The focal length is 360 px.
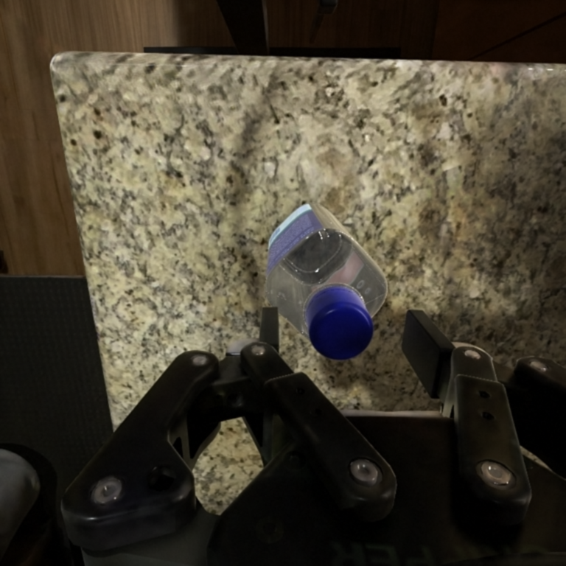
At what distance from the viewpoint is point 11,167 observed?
46.28 inches

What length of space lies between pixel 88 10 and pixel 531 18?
111.9cm

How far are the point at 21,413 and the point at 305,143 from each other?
1.77 meters

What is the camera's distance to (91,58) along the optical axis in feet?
0.93

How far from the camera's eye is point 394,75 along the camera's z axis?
288 mm

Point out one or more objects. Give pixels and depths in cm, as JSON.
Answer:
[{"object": "bottle", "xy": [292, 261], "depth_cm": 20.2}]

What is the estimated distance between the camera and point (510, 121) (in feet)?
0.99

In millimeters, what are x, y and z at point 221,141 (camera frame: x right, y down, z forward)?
(-52, -119, 303)

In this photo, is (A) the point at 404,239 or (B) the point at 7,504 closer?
(A) the point at 404,239

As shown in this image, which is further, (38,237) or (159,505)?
(38,237)

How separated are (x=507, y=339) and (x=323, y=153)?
10.54 inches

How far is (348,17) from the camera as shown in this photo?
3.439 feet

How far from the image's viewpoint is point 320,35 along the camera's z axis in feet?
3.48

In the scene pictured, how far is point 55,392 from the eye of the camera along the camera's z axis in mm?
1474

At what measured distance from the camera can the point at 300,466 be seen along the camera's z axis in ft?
0.26

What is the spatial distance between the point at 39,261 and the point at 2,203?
0.724 feet

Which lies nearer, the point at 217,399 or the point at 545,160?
the point at 217,399

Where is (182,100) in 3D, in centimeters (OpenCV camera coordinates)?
(-8.2, -14.8, 29.2)
